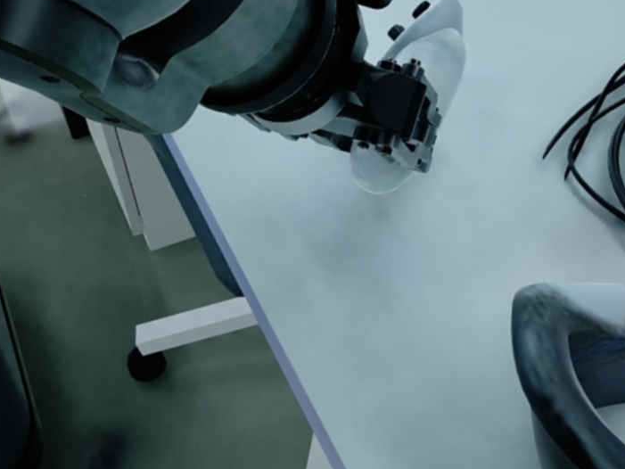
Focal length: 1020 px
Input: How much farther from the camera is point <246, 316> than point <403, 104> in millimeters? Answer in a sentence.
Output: Subtracting the depth of point <403, 104> from that of point <246, 316> gives 951 millimetres.
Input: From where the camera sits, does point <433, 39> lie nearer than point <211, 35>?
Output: no
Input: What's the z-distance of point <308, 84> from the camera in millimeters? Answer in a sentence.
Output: Judging by eye, point <308, 84> is 382 millimetres from the camera.
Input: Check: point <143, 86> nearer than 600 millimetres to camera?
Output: yes
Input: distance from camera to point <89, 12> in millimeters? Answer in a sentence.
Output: The z-distance from the camera to point <89, 12> is 256 millimetres.
